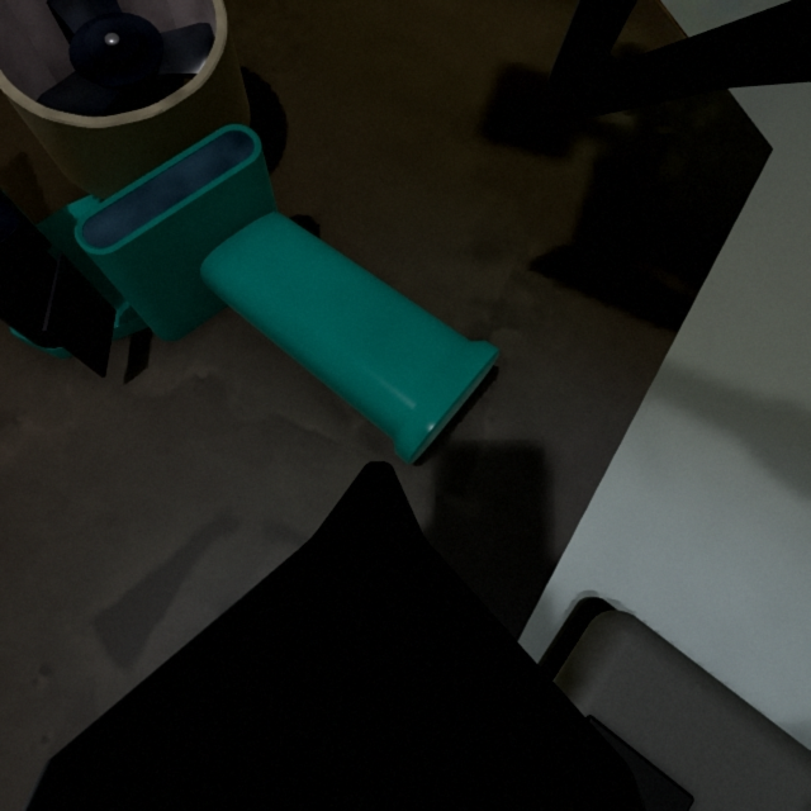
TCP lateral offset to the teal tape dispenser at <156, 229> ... 7.4 centimeters to the left
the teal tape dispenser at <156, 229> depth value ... 19.8 centimeters
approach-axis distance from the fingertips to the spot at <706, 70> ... 5.3 centimeters
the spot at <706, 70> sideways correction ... 6.6 centimeters to the right
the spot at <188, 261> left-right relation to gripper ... left
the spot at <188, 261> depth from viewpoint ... 22.3 centimeters
